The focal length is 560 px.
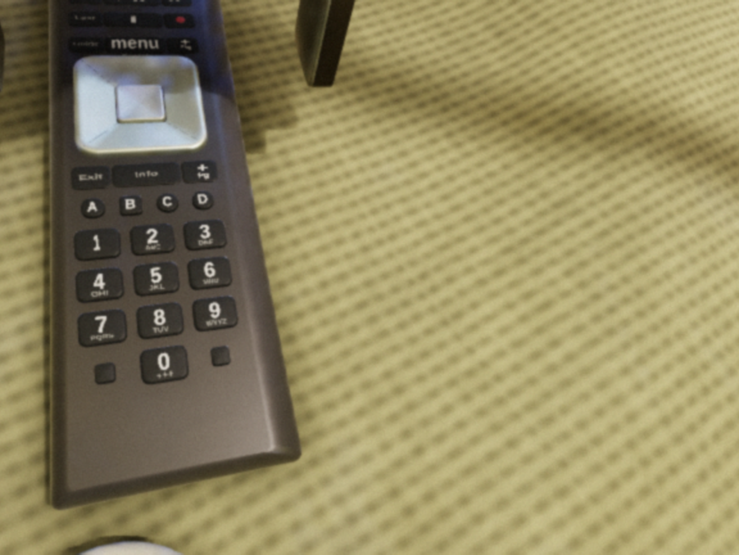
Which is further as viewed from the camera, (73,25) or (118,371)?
(73,25)

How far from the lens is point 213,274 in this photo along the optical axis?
140mm

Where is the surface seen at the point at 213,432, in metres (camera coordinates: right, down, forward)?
(-0.036, 0.036, 0.128)

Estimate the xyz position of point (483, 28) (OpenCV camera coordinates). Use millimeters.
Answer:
(47, -103, 233)

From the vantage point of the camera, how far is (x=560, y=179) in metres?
0.199

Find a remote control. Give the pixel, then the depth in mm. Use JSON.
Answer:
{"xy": [205, 346], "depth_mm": 134}

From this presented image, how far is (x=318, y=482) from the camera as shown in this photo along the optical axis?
14.4 centimetres

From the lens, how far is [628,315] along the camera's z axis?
174 millimetres

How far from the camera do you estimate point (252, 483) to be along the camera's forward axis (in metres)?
0.141

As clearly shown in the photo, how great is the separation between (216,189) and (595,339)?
0.393ft

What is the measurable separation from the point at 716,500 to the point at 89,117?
0.653 ft

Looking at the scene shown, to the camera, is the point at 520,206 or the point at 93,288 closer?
the point at 93,288

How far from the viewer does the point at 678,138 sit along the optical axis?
21.2 centimetres

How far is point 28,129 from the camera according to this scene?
17.1cm

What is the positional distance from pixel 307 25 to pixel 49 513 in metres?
0.135

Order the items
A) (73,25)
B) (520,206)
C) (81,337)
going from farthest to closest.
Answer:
(520,206) > (73,25) > (81,337)

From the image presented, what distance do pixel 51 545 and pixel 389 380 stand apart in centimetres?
9.1

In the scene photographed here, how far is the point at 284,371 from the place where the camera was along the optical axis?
0.141 m
